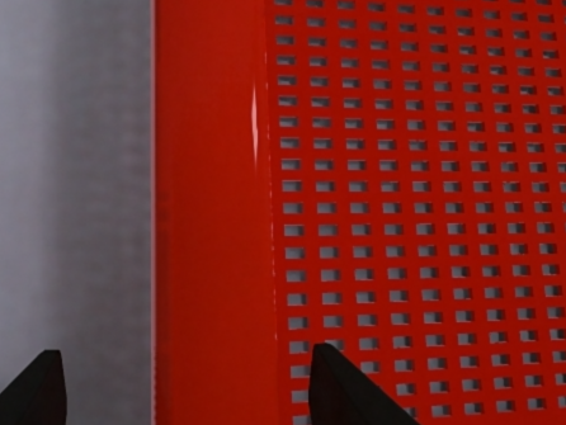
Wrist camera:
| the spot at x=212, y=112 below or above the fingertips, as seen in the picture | above |
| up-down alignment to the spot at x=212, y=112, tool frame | 4.8 centimeters up |
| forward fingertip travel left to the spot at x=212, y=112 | 0.6 centimeters |
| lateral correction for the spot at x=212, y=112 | 0.4 centimeters to the right |
